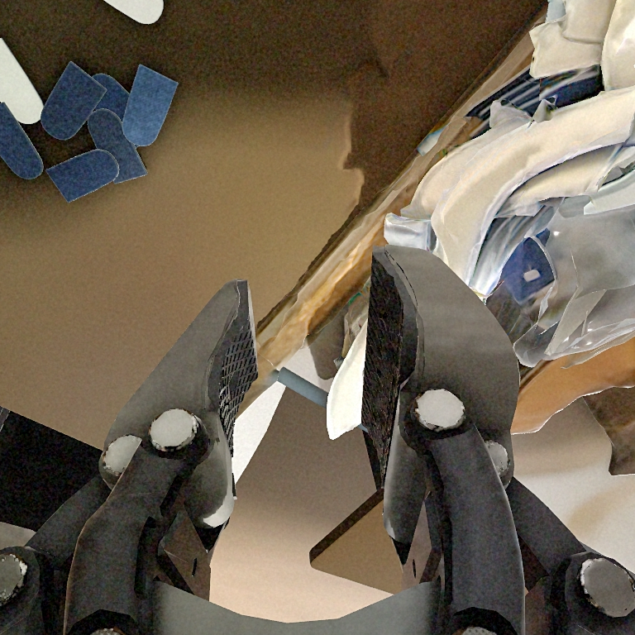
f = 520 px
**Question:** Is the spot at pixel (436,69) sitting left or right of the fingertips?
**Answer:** Aligning the TCP with the spot at pixel (436,69) requires a shift to the right.

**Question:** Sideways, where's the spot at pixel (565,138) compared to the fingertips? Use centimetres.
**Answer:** To be in line with the spot at pixel (565,138), the fingertips should slide 10.1 cm to the right.

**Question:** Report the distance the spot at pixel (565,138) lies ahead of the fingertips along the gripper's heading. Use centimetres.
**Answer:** Along the gripper's pointing direction, the spot at pixel (565,138) lies ahead of the fingertips by 10.0 cm.

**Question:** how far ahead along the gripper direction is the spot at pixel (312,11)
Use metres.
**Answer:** Looking down the gripper's axis, the fingertips are behind the spot at pixel (312,11) by 0.184 m.

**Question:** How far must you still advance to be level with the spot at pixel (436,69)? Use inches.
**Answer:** The remaining forward travel before the fingers are even with the spot at pixel (436,69) is 7.2 in.

